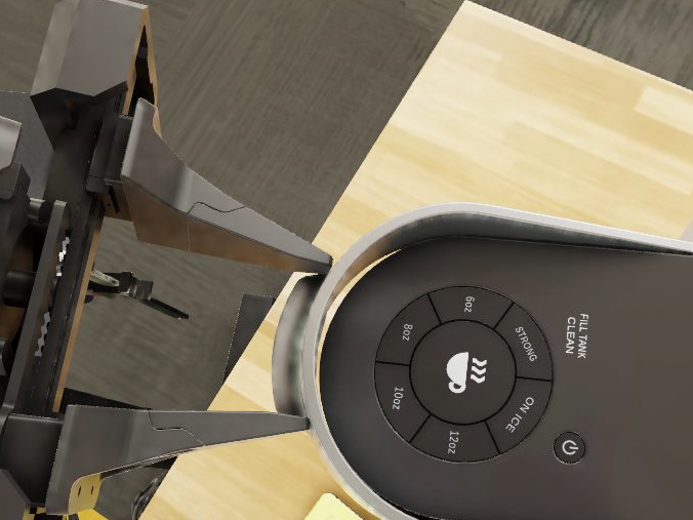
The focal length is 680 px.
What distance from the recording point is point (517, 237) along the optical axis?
26.2cm

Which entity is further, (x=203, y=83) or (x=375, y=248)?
(x=203, y=83)

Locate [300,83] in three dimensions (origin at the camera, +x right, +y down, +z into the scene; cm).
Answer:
(-9.8, -39.0, 157.9)

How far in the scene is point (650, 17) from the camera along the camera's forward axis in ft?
4.78

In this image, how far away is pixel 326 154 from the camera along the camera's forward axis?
4.937ft

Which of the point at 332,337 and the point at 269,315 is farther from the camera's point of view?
the point at 269,315

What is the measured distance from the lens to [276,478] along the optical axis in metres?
0.56

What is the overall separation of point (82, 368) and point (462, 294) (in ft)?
4.43

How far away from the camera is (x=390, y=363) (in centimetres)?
25.3

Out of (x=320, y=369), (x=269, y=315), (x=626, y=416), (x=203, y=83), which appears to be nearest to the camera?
(x=626, y=416)

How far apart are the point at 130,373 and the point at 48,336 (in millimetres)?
1279

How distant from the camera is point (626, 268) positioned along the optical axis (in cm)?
25.0

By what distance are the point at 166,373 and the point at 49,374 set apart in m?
1.25

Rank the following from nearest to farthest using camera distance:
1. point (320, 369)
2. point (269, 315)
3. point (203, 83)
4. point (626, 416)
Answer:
point (626, 416), point (320, 369), point (269, 315), point (203, 83)

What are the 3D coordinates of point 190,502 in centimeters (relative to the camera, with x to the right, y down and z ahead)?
(-13.0, 20.4, 56.6)

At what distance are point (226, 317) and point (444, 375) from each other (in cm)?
121.2

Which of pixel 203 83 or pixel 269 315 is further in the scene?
pixel 203 83

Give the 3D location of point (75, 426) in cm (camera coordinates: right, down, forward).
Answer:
(-7.3, 4.5, 18.6)

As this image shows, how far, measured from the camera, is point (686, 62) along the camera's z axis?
4.608ft

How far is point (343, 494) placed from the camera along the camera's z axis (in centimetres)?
54.2

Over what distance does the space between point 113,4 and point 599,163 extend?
0.47 metres

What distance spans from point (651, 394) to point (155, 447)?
169 mm

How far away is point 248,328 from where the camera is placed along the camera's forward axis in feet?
4.36
